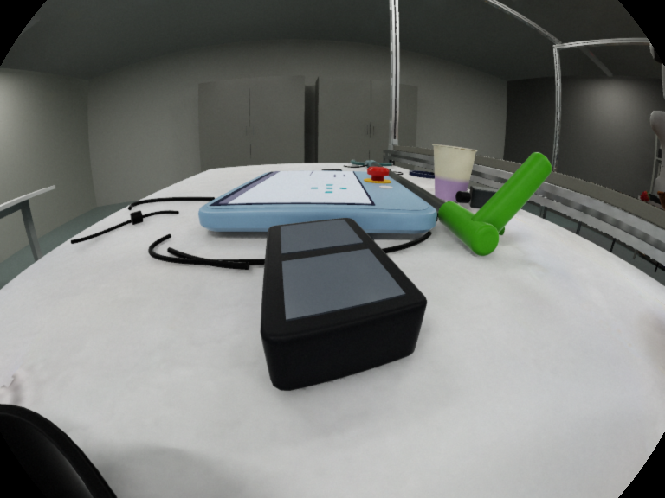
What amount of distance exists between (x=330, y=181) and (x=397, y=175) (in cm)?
18.4

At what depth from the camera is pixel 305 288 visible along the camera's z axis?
97 mm

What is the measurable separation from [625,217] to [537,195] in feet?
0.57

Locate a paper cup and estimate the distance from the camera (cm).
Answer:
(456, 172), 36.5 cm

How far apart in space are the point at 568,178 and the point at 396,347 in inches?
16.70

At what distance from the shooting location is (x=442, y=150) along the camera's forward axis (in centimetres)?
36.3

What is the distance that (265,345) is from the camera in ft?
0.25

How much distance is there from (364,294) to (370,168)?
11.48 inches

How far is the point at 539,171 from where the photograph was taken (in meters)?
0.16

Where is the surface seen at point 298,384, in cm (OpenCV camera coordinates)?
(-1.2, 4.8, 8.3)

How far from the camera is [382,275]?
0.351 ft

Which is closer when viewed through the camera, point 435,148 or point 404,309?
point 404,309

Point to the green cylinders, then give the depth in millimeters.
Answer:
(497, 217), 184 millimeters

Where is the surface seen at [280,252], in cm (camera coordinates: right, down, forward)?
(-2.6, 0.2, 12.8)

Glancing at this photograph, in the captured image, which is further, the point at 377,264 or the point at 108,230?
the point at 108,230

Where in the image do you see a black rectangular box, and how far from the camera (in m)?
(316, 295), 0.093 m

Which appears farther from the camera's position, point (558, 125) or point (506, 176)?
point (558, 125)

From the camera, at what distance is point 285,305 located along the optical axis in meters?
0.09

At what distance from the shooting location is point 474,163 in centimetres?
52.6

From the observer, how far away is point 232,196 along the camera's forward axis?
0.838 feet
